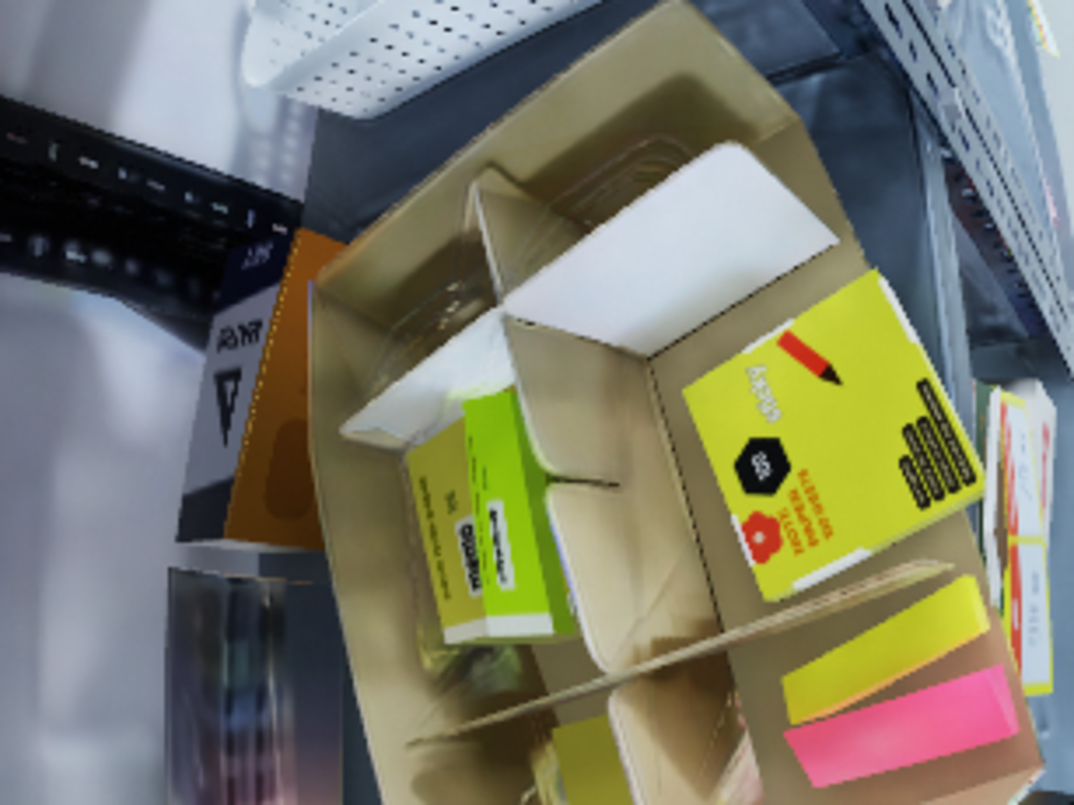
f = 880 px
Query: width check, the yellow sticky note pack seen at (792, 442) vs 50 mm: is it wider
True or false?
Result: true
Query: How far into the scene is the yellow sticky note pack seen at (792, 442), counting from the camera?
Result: The camera depth at the yellow sticky note pack seen at (792, 442) is 273 mm.
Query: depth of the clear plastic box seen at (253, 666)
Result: The distance from the camera to the clear plastic box seen at (253, 666) is 361 mm.
